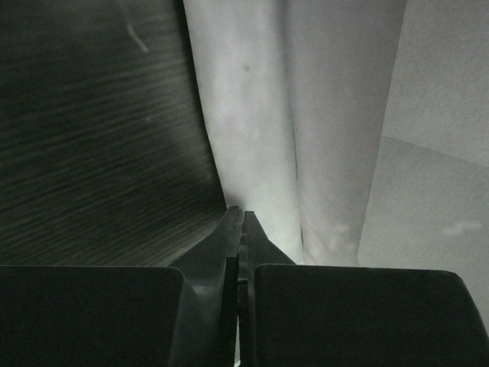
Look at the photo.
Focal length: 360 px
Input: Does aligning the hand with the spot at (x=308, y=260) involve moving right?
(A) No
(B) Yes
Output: (B) Yes
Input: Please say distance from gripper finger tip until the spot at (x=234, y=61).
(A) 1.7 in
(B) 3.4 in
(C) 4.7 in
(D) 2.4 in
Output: (D) 2.4 in
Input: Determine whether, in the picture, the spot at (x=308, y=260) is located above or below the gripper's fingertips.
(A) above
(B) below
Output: (B) below
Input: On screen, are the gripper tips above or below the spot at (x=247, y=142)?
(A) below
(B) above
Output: (A) below
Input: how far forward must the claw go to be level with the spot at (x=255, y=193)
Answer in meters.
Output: 0.009 m
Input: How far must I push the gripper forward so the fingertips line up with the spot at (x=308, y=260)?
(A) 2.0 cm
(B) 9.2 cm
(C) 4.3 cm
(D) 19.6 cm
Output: (A) 2.0 cm
